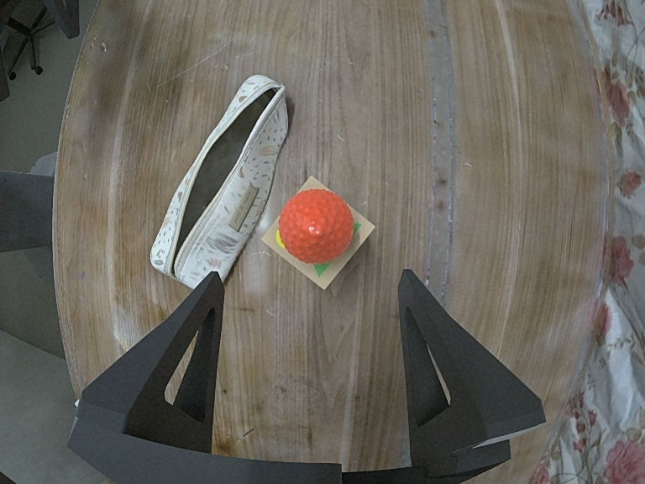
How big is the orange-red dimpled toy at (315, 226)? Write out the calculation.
True span ≈ 3.8 cm
Edges: (278, 226), (353, 226)
Span in pixels = 353 − 278 = 75 px
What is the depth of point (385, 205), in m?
0.285
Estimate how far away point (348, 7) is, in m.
0.267
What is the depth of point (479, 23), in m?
0.267
